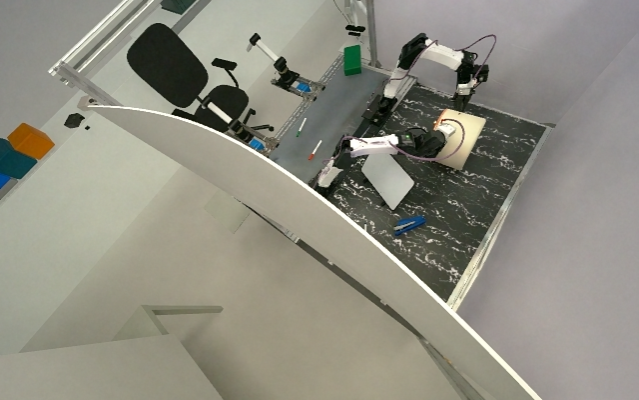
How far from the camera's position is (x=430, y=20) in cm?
121.3

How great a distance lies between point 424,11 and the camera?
47.09 inches

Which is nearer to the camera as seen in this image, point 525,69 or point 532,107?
point 525,69

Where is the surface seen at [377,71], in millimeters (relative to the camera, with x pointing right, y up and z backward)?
(376, 825, -1630)

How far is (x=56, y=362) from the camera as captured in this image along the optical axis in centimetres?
86.3

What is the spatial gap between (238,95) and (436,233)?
204.3cm

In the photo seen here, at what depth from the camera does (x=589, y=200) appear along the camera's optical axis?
0.483 meters

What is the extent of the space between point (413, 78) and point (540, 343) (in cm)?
151.0

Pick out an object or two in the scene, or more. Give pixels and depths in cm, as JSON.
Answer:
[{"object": "green box", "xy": [354, 58], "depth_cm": 164.4}, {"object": "whiteboard", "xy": [383, 181], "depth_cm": 123.8}]

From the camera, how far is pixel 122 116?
0.653 m

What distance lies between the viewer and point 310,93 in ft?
5.523

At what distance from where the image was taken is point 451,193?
121.9 cm

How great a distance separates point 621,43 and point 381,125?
2.980 feet

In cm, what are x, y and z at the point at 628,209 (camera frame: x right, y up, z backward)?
(45.1, -1.4, -37.0)

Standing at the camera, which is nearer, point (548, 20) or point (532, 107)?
point (548, 20)

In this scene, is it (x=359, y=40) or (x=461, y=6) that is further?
(x=359, y=40)

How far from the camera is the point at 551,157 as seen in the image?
92.0 centimetres

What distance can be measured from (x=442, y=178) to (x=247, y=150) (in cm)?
109.6
